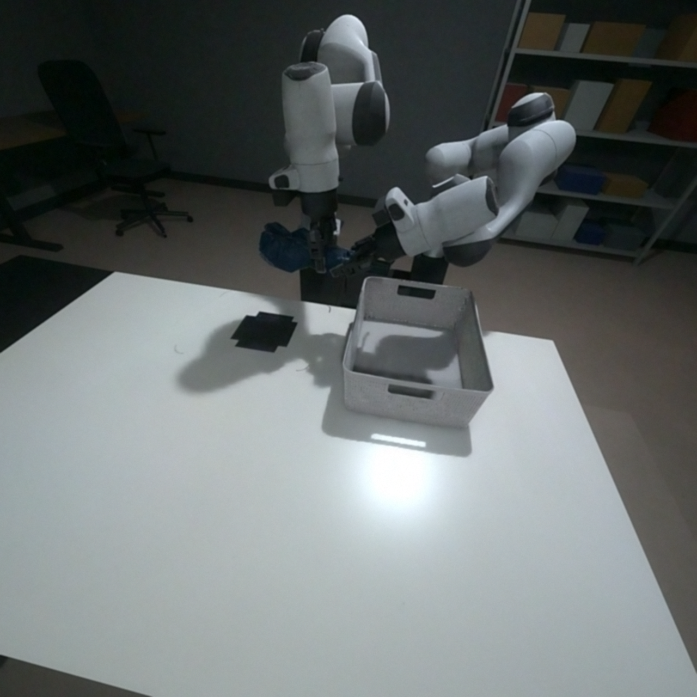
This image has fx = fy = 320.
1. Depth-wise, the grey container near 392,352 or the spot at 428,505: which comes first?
The spot at 428,505 is closest.
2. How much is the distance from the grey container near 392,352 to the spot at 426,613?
About 51.4 centimetres, straight-line.
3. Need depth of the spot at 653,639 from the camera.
About 44.2 centimetres.
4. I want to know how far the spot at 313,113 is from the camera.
I'd estimate 52.2 centimetres.
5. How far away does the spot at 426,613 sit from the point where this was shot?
Somewhere near 44.8 centimetres.
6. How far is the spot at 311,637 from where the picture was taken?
About 42.2 centimetres from the camera.
